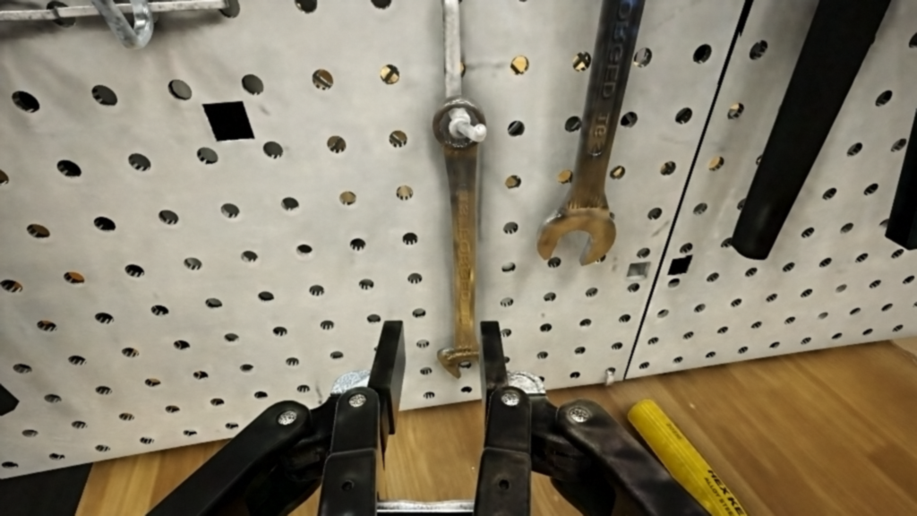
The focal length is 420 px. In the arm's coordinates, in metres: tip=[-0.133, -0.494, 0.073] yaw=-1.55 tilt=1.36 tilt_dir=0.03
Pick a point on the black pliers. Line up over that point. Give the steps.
Black pliers: pixel (788, 142)
Going straight down, the gripper lands at: (453, 487)
Gap right in the picture ≈ 0.137 m
Gap up in the picture ≈ 0.046 m
Picture right, in the arm's axes = (cos(yaw), sin(yaw)) = (cos(-1.55), sin(-1.55)) = (0.021, -1.000)
Picture up, in the arm's axes = (-sin(yaw), cos(yaw)) = (1.000, 0.021)
Move = gap right * picture right + gap up * picture up = 0.137 * (0.021, -1.000) + 0.046 * (1.000, 0.021) = (0.049, -0.136) m
Goal = tip + move = (-0.133, -0.494) + (0.049, -0.136) = (-0.084, -0.630) m
Distance to move = sqrt(0.049^2 + (-0.136)^2) = 0.145 m
Lined up before the move (within 0.02 m)? 0.145 >= 0.02, so no
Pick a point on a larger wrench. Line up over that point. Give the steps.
Larger wrench: pixel (606, 84)
Going straight down, the gripper lands at: (453, 487)
Gap right in the picture ≈ 0.061 m
Gap up in the picture ≈ 0.043 m
Picture right, in the arm's axes = (cos(yaw), sin(yaw)) = (cos(-1.55), sin(-1.55)) = (0.021, -1.000)
Picture up, in the arm's axes = (-sin(yaw), cos(yaw)) = (1.000, 0.021)
Move = gap right * picture right + gap up * picture up = 0.061 * (0.021, -1.000) + 0.043 * (1.000, 0.021) = (0.044, -0.060) m
Goal = tip + move = (-0.133, -0.494) + (0.044, -0.060) = (-0.089, -0.554) m
Distance to move = sqrt(0.044^2 + (-0.060)^2) = 0.074 m
Lined up before the move (within 0.02 m)? 0.074 >= 0.02, so no
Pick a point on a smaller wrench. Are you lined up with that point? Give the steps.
Smaller wrench: pixel (463, 177)
Going straight down, the gripper lands at: (453, 487)
Gap right in the picture ≈ 0.009 m
Gap up in the picture ≈ 0.051 m
Picture right, in the arm's axes = (cos(yaw), sin(yaw)) = (cos(-1.55), sin(-1.55)) = (0.021, -1.000)
Picture up, in the arm's axes = (-sin(yaw), cos(yaw)) = (1.000, 0.021)
Move = gap right * picture right + gap up * picture up = 0.009 * (0.021, -1.000) + 0.051 * (1.000, 0.021) = (0.051, -0.008) m
Goal = tip + move = (-0.133, -0.494) + (0.051, -0.008) = (-0.082, -0.502) m
Distance to move = sqrt(0.051^2 + (-0.008)^2) = 0.052 m
Lined up (within 0.02 m)? 0.052 >= 0.02, so no
